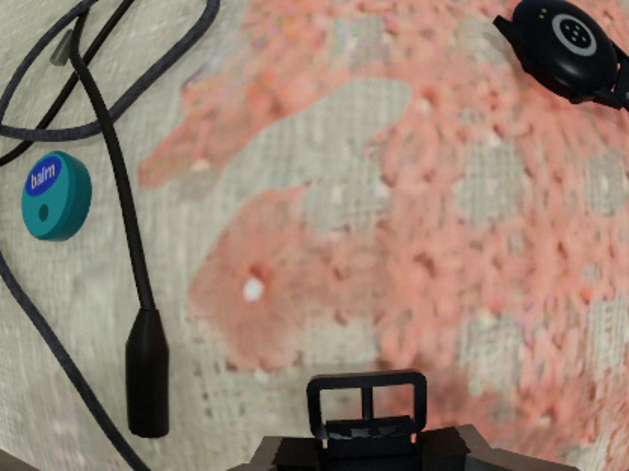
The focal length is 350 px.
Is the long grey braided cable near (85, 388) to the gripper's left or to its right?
Left
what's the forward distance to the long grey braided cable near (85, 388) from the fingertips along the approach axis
6mm
